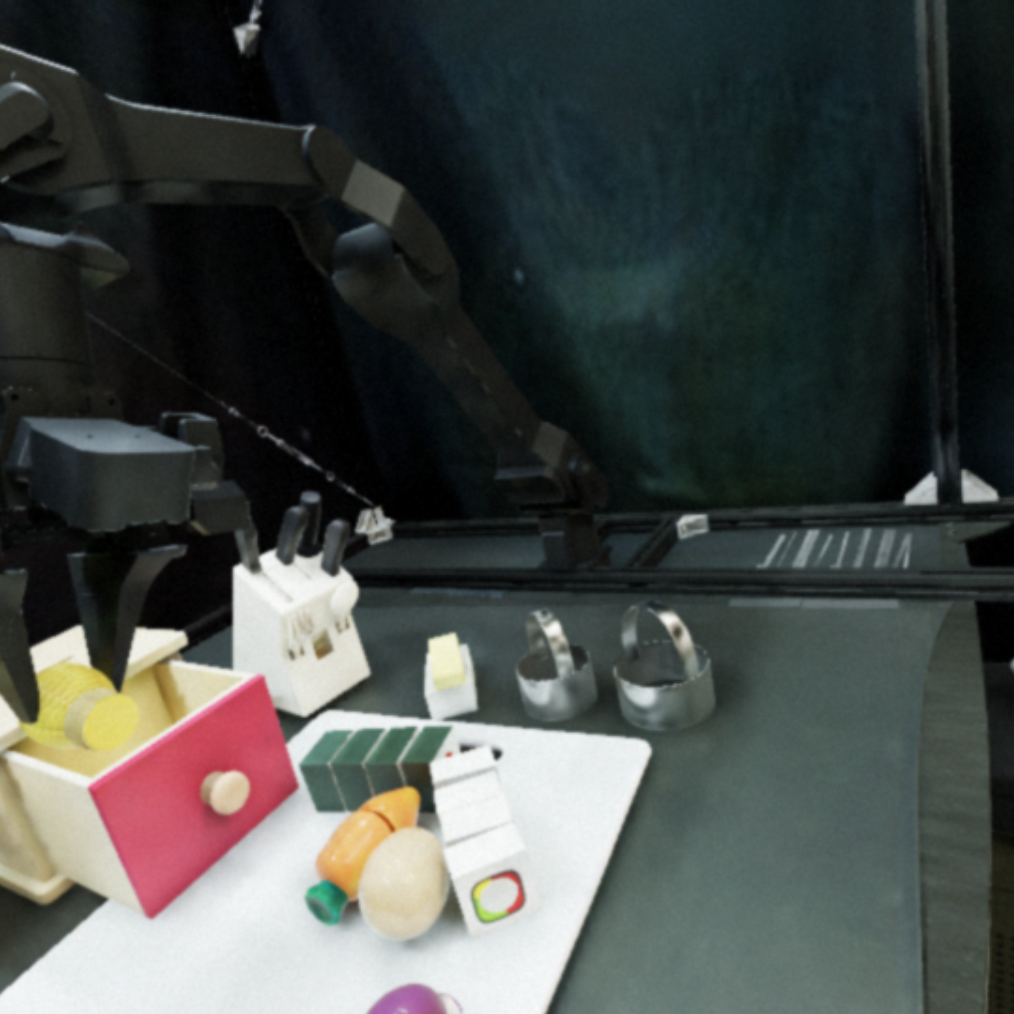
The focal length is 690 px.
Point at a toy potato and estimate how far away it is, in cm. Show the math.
Position in the image: (389, 896)
Opposite edges: (358, 888), (448, 888)
Size in the image = 448 - 358 = 90 px
Real size ≈ 4.1 cm
Depth = focal length * real size / size in the image = 690 * 4.1 / 90 = 31.4 cm
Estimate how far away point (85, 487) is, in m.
0.255
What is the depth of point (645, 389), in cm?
84.0
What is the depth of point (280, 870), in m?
0.391
